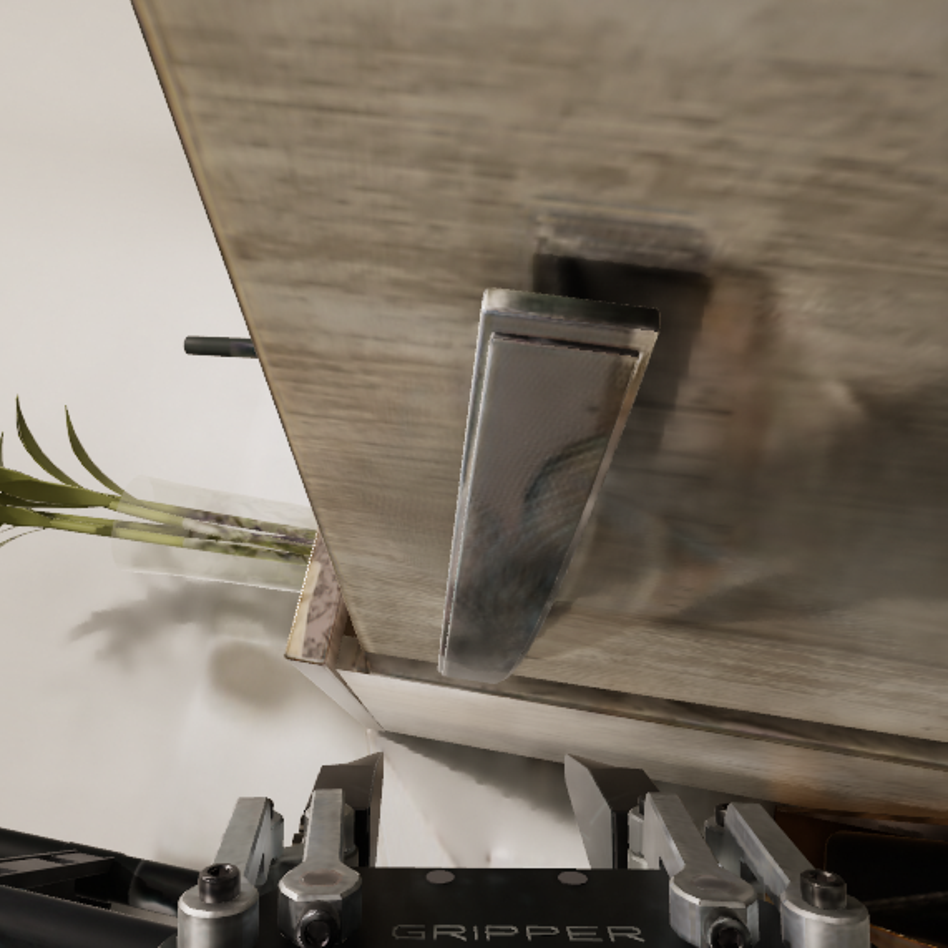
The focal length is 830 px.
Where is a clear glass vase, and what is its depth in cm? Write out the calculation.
Position in the image: (263, 557)
Opposite edges: (207, 579), (220, 489)
Size in the image = sqrt((220 - 207)**2 + (579 - 489)**2) = 91 px
Actual size ~ 7.2 cm
Distance from the camera = focal length * actual size / size in the image = 830 * 7.2 / 91 = 65.7 cm
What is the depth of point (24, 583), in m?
0.790
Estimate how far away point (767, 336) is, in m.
0.118
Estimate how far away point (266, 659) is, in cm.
75.7
